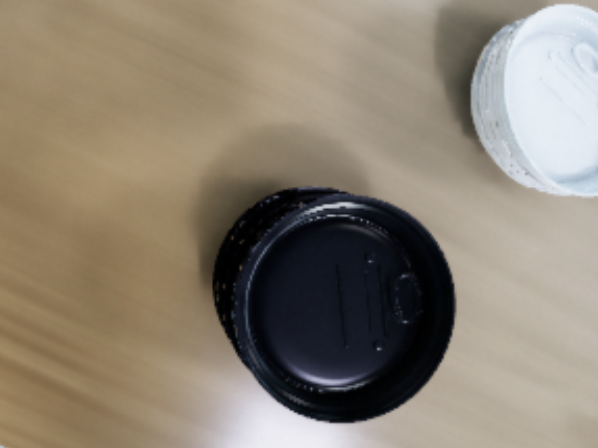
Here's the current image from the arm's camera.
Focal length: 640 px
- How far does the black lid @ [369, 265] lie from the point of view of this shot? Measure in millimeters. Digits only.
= 245
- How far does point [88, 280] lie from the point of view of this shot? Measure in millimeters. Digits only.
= 272
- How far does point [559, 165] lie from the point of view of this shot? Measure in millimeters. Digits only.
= 272
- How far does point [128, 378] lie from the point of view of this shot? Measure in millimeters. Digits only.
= 277
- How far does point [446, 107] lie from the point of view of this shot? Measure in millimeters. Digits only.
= 302
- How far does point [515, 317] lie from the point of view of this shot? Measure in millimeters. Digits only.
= 313
